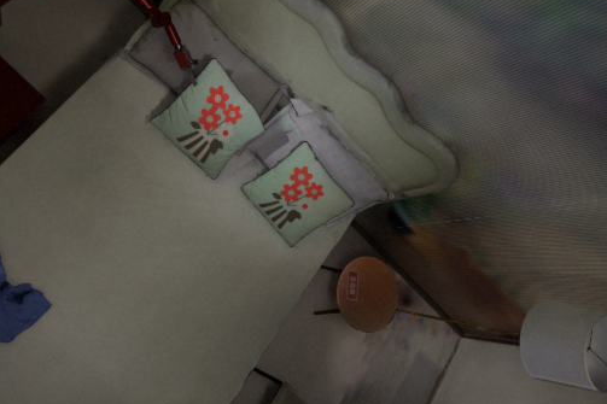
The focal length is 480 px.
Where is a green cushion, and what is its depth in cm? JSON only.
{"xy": [209, 118], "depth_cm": 217.2}
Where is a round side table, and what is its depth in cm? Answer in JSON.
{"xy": [361, 287], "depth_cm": 284.9}
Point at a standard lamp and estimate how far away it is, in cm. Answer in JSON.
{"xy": [548, 341], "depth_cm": 215.2}
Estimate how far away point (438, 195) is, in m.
2.600
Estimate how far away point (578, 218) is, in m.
2.140
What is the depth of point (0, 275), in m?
1.931
